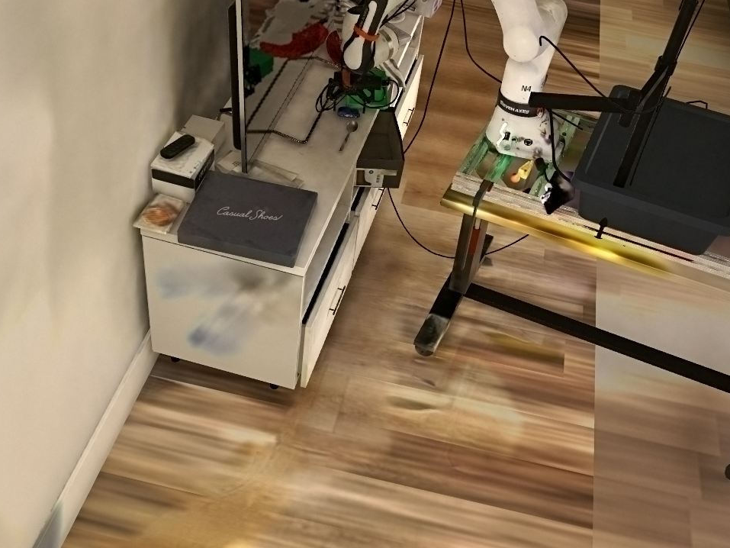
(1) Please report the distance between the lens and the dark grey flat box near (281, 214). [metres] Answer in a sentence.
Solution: The distance between the lens and the dark grey flat box near (281, 214) is 2.30 metres.
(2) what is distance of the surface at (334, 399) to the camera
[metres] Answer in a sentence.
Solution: From the lens, the surface at (334, 399) is about 2.70 metres away.
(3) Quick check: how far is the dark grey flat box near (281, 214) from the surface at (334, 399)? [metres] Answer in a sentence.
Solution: Going straight from the dark grey flat box near (281, 214) to the surface at (334, 399) covers 0.69 metres.
